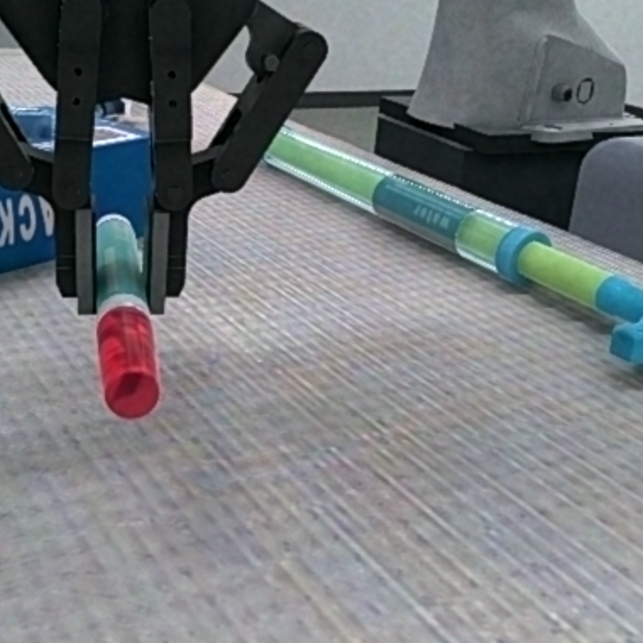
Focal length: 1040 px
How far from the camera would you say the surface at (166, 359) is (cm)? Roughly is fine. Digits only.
42
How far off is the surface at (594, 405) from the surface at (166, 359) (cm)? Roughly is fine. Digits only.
17
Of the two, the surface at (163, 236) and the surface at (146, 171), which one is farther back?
surface at (146, 171)
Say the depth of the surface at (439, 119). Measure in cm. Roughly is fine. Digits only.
92
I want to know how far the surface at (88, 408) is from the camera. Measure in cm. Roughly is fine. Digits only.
38
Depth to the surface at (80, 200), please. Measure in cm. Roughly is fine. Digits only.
33
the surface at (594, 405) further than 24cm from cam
Yes.
